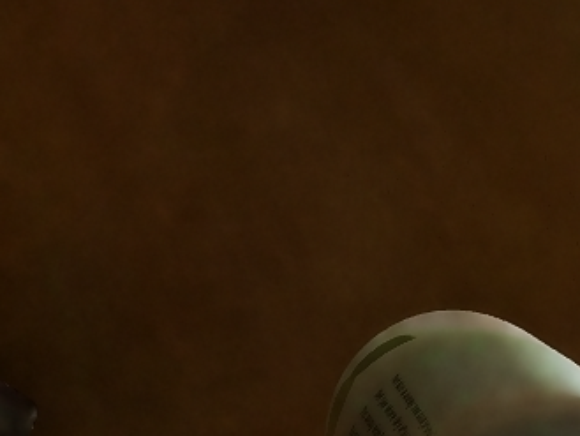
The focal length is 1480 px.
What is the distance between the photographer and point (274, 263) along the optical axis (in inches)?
14.85

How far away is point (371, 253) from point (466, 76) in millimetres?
51

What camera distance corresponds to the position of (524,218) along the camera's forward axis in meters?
0.375

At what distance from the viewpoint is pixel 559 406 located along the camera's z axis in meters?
0.166

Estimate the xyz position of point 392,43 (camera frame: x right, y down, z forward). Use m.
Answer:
(0.026, -0.044, 0.377)

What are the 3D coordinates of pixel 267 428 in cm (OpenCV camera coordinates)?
(-0.6, 5.4, 37.7)

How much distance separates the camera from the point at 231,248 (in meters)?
0.378

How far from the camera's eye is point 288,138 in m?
0.378

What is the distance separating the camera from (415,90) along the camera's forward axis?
37.7 cm

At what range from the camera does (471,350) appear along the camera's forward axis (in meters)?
0.235

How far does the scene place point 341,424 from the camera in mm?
256

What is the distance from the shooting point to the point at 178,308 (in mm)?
378

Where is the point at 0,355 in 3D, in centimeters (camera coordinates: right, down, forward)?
(-7.4, 3.5, 38.0)
